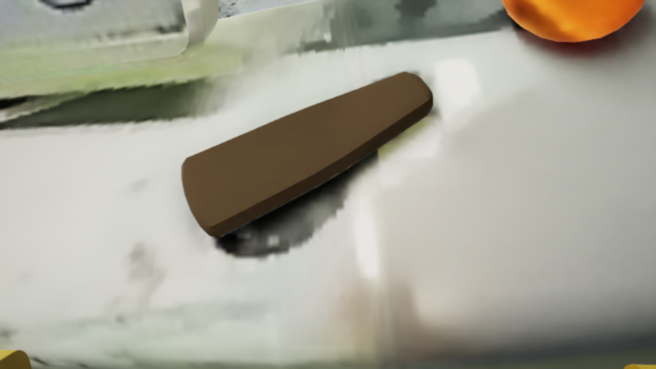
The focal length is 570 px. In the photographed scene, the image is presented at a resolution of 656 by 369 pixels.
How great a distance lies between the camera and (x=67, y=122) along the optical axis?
0.146 meters

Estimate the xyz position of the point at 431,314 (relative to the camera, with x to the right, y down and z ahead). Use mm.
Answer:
(20, 25, 110)

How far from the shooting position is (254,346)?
11.2cm

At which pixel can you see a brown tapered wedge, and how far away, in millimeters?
[273, 161], 122 millimeters

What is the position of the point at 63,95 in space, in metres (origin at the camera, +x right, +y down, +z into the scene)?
(-0.069, -0.023, 0.151)

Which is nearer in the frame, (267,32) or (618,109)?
(618,109)

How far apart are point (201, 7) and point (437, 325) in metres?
0.088

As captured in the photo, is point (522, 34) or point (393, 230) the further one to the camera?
point (522, 34)

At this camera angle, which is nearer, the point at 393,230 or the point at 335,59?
the point at 393,230

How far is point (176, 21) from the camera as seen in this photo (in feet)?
0.431

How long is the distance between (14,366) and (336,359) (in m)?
0.055

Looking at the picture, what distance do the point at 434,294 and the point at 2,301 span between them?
8.9 cm

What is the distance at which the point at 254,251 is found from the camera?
0.120m

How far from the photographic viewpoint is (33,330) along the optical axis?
4.63 inches

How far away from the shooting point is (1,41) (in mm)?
137

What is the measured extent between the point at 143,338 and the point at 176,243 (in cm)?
2.1

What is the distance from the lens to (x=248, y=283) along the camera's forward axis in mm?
117

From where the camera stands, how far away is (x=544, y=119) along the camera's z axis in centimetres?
13.0
